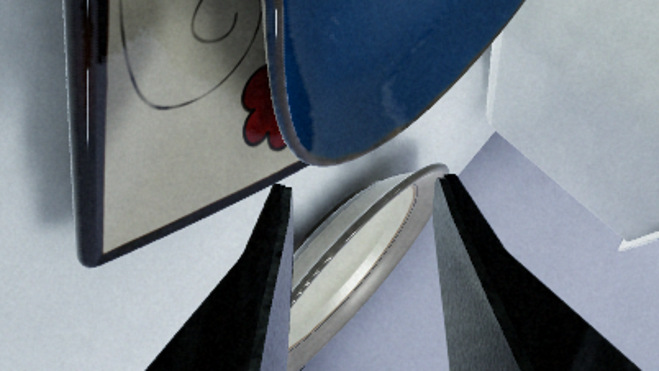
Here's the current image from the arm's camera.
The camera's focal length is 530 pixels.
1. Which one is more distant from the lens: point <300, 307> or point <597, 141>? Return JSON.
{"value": "point <300, 307>"}
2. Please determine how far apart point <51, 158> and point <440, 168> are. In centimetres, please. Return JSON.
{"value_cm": 26.9}
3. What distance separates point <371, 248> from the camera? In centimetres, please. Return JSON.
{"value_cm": 47.1}
